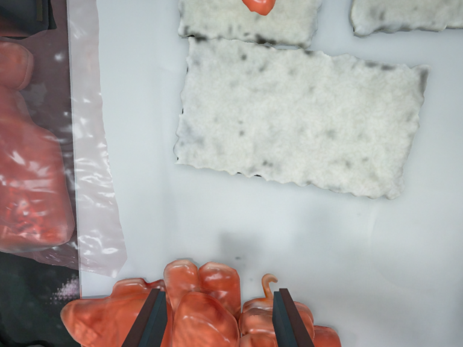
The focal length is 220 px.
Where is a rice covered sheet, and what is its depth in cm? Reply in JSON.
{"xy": [283, 136], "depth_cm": 17.7}
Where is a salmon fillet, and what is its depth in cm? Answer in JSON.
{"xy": [265, 302], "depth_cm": 19.2}
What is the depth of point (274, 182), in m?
0.190
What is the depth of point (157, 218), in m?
0.198
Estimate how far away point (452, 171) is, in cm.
18.1
